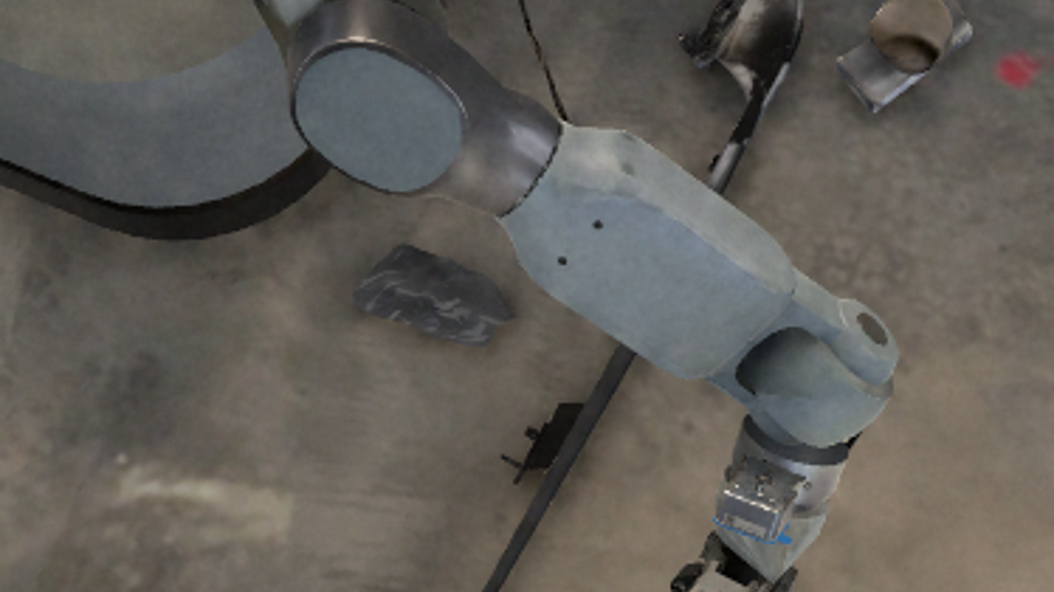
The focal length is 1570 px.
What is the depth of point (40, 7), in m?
1.144
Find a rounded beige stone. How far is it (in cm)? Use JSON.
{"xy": [911, 52], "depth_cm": 136.9}
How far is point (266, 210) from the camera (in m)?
1.303
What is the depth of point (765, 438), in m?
1.058
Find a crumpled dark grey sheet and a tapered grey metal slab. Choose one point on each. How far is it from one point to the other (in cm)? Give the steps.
Crumpled dark grey sheet: at (457, 288), depth ≈ 134.7 cm
Tapered grey metal slab: at (872, 88), depth ≈ 139.4 cm
Gap across the image ≈ 41.0 cm
Depth gap = 139.4 - 134.7 = 4.7 cm
Total distance = √(gap across the image² + depth gap²) = √(41.0² + 4.7²) = 41.3 cm
